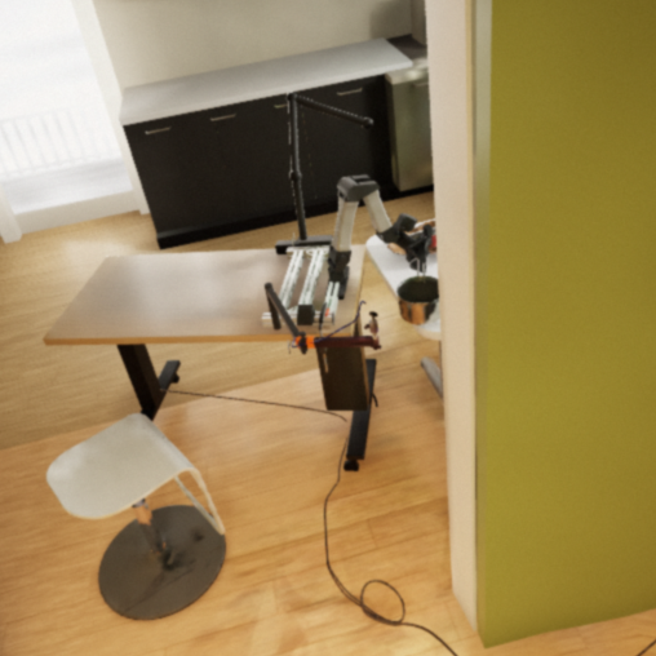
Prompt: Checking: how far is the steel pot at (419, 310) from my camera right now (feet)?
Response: 7.4 feet

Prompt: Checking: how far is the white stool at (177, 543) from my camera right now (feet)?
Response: 8.3 feet

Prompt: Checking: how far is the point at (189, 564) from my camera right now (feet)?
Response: 8.1 feet

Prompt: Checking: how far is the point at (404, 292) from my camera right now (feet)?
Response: 7.8 feet

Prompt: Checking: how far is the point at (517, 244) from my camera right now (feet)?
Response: 4.1 feet

